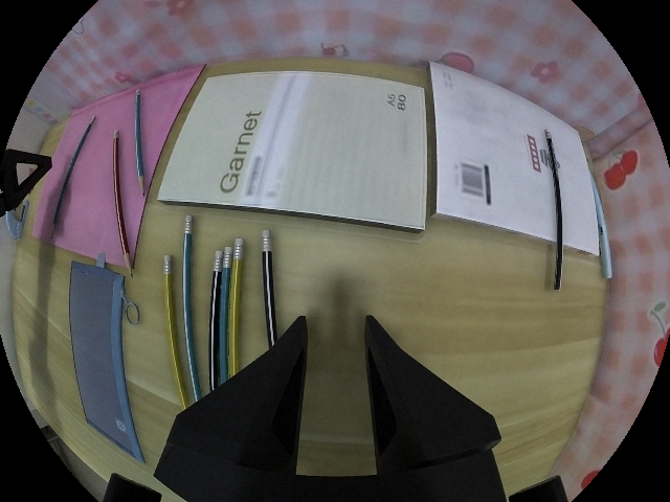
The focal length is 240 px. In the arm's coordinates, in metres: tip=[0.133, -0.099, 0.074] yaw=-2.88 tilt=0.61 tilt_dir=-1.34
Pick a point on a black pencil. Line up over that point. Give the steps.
Black pencil: at (266, 265)
Going straight down, the gripper lands at: (335, 312)
Offset right in the image ≈ -0.045 m
Offset up in the image ≈ 0.032 m
Image right, in the arm's axes = (cos(yaw), sin(yaw)) = (cos(-2.88), sin(-2.88)) = (-0.966, -0.259)
Image up, in the arm's axes = (-sin(yaw), cos(yaw)) = (0.259, -0.966)
Move = offset right × image right + offset up × image up = -0.045 × (-0.966, -0.259) + 0.032 × (0.259, -0.966) = (0.052, -0.019) m
Target = tip + move = (0.133, -0.099) + (0.052, -0.019) = (0.185, -0.118) m
Length of the move = √(0.052² + (-0.019)²) = 0.055 m
Lined up before moving (within 0.02 m)? 0.055 ≥ 0.02, so no
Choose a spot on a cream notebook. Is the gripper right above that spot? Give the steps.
Cream notebook: at (302, 167)
Going straight down, the gripper lands at: (335, 312)
Offset right in the image ≈ -0.022 m
Offset up in the image ≈ 0.098 m
Image right, in the arm's axes = (cos(yaw), sin(yaw)) = (cos(-2.88), sin(-2.88)) = (-0.966, -0.259)
Image up, in the arm's axes = (-sin(yaw), cos(yaw)) = (0.259, -0.966)
Move = offset right × image right + offset up × image up = -0.022 × (-0.966, -0.259) + 0.098 × (0.259, -0.966) = (0.047, -0.089) m
Target = tip + move = (0.133, -0.099) + (0.047, -0.089) = (0.180, -0.188) m
Length of the move = √(0.047² + (-0.089)²) = 0.101 m
Lined up (within 0.02 m)? 0.101 ≥ 0.02, so no
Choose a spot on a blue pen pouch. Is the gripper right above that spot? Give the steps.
Blue pen pouch: at (93, 317)
Going straight down, the gripper lands at: (335, 312)
Offset right in the image ≈ -0.244 m
Offset up in the image ≈ -0.025 m
Image right, in the arm's axes = (cos(yaw), sin(yaw)) = (cos(-2.88), sin(-2.88)) = (-0.966, -0.259)
Image up, in the arm's axes = (-sin(yaw), cos(yaw)) = (0.259, -0.966)
Move = offset right × image right + offset up × image up = -0.244 × (-0.966, -0.259) + (-0.025) × (0.259, -0.966) = (0.229, 0.087) m
Target = tip + move = (0.133, -0.099) + (0.229, 0.087) = (0.362, -0.012) m
Length of the move = √(0.229² + 0.087²) = 0.245 m
Lined up (within 0.02 m)? 0.245 ≥ 0.02, so no
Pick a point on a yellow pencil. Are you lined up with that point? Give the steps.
Yellow pencil: at (169, 315)
Going straight down, the gripper lands at: (335, 312)
Offset right in the image ≈ -0.128 m
Offset up in the image ≈ -0.008 m
Image right, in the arm's axes = (cos(yaw), sin(yaw)) = (cos(-2.88), sin(-2.88)) = (-0.966, -0.259)
Image up, in the arm's axes = (-sin(yaw), cos(yaw)) = (0.259, -0.966)
Move = offset right × image right + offset up × image up = -0.128 × (-0.966, -0.259) + (-0.008) × (0.259, -0.966) = (0.122, 0.041) m
Target = tip + move = (0.133, -0.099) + (0.122, 0.041) = (0.255, -0.058) m
Length of the move = √(0.122² + 0.041²) = 0.129 m
Lined up (within 0.02 m)? 0.129 ≥ 0.02, so no
